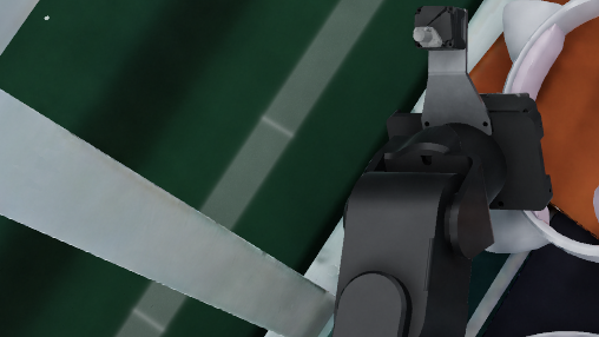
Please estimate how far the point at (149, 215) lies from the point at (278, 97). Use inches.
15.2

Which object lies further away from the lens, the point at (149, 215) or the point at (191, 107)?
point at (191, 107)

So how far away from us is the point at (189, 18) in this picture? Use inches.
40.2

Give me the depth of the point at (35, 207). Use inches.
20.6

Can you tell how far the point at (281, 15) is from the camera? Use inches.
39.3

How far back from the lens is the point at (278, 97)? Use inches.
38.6

